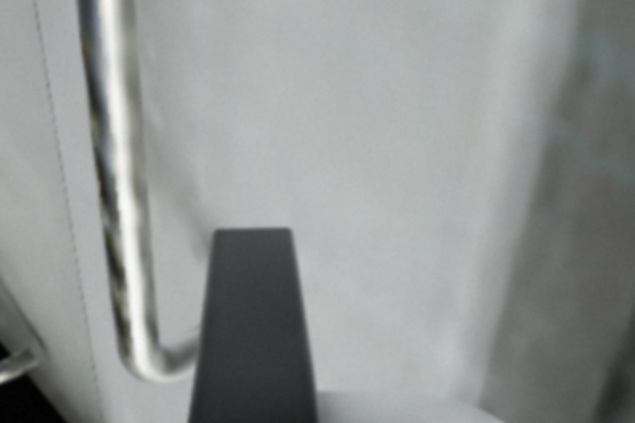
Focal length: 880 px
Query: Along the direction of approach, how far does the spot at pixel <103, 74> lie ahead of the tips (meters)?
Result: 0.05 m.
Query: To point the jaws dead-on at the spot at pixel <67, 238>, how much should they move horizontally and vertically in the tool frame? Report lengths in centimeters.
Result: Move the gripper 4 cm left and 5 cm down.
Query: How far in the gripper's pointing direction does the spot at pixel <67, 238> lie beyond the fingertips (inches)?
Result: I'd say 7 in.
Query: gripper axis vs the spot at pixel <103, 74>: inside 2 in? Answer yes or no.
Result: Yes
